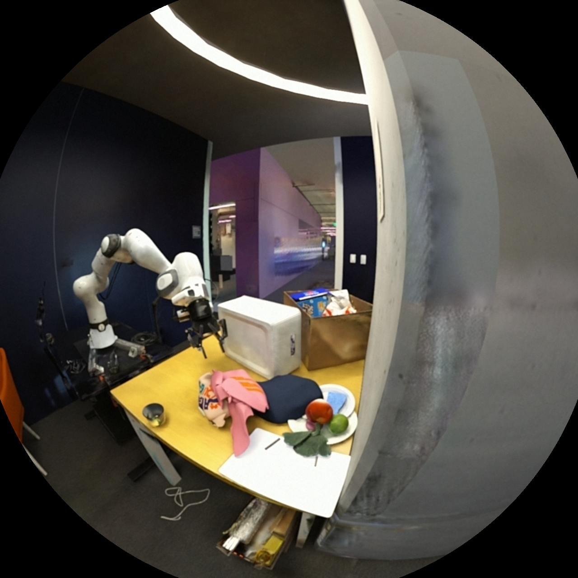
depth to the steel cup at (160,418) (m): 0.500
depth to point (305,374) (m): 0.884
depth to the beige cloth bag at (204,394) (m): 0.584
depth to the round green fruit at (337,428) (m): 0.517
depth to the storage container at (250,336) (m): 0.862
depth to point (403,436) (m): 0.200
